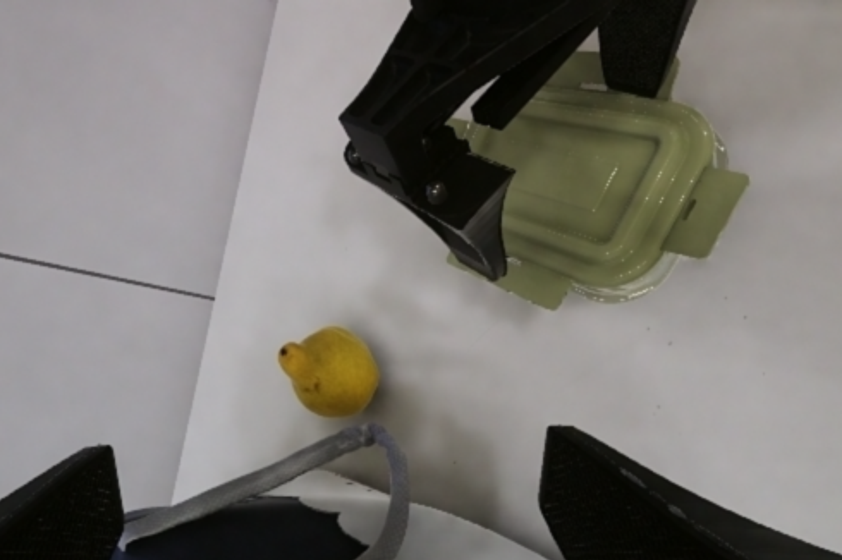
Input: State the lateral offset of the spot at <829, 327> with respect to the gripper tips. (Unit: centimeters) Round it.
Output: Right 23 cm
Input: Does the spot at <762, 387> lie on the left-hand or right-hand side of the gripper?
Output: Right
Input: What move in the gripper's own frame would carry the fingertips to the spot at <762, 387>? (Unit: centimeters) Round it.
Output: Right 21 cm, down 4 cm and forward 11 cm
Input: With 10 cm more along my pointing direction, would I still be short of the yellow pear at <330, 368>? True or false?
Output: True
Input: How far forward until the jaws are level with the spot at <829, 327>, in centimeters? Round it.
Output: Approximately 11 cm
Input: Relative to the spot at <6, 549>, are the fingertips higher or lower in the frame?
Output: Higher
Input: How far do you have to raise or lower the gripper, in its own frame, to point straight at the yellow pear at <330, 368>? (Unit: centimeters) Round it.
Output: Down 8 cm
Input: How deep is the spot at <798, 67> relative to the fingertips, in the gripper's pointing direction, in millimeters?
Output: Approximately 170 mm
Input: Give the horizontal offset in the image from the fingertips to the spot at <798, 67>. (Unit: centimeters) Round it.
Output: Right 24 cm
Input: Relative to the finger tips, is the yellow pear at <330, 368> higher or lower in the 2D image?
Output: Higher
